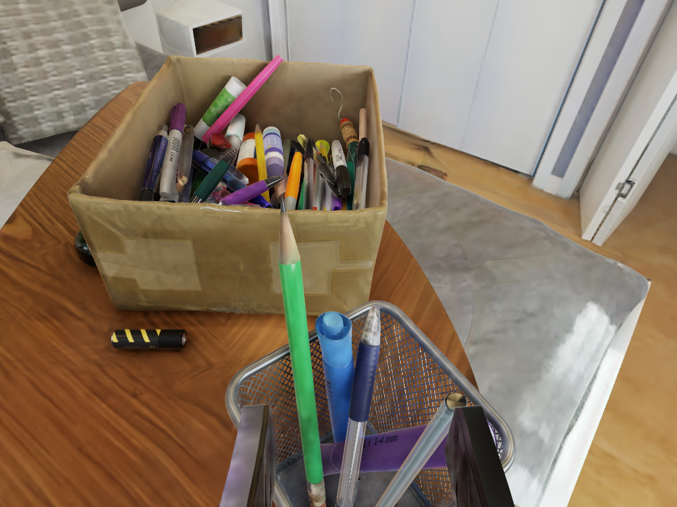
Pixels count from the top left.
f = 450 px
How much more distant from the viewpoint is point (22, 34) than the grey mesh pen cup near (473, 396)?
~110.8 cm
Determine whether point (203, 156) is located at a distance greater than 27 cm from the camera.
yep
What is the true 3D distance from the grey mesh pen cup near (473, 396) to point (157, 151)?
~31.9 cm
